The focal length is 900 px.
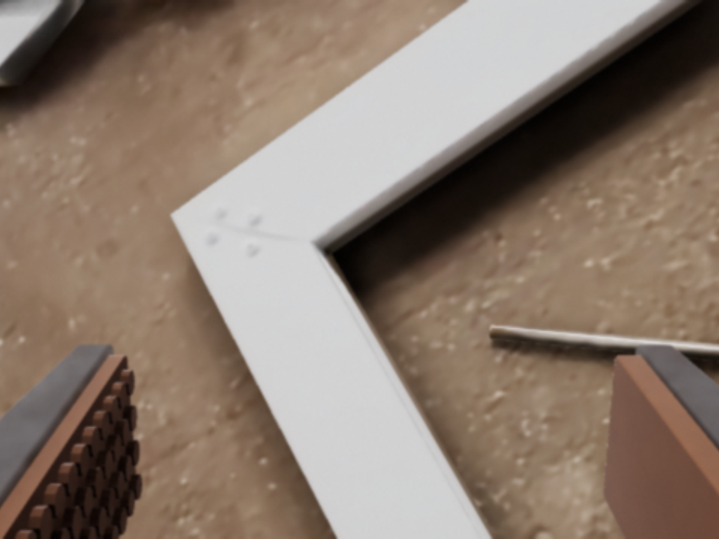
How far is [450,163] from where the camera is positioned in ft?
1.132

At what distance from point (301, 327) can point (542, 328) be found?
8.9 cm

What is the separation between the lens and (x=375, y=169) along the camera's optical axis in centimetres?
34.0

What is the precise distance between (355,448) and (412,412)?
24 mm

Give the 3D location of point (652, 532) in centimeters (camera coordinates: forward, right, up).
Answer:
(9.9, 3.2, -2.9)

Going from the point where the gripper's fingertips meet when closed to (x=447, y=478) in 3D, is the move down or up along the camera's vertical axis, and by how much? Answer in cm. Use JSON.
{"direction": "down", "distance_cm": 5.4}

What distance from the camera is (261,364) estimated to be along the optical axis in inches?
13.41

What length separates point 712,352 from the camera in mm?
305

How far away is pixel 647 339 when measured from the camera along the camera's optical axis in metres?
0.314

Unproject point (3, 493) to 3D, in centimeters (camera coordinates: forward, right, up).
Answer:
(7.9, -3.1, -2.0)

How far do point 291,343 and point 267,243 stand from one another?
0.041m

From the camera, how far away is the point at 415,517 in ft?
1.022

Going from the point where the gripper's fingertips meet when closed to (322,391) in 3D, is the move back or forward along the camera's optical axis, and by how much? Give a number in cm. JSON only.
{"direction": "forward", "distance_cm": 20.9}

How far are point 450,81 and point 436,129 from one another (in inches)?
0.75

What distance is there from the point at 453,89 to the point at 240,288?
11.1 centimetres

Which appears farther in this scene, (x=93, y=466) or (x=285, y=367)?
(x=285, y=367)

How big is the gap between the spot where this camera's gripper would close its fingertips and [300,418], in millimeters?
215

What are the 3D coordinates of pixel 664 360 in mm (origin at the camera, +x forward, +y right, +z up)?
(108, 37, -11)

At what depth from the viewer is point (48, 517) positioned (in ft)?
0.266

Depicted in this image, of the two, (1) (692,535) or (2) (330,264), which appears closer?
(1) (692,535)

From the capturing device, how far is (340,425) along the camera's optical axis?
32.6cm

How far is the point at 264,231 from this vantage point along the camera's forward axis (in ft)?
1.150

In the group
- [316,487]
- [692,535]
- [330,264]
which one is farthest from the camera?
[330,264]

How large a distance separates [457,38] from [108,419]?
26.8 cm

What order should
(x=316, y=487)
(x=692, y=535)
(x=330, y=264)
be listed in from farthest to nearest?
1. (x=330, y=264)
2. (x=316, y=487)
3. (x=692, y=535)

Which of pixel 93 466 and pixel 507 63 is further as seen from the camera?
pixel 507 63

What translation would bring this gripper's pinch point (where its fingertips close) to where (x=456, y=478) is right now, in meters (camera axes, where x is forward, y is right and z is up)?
(0.200, 0.033, -0.056)
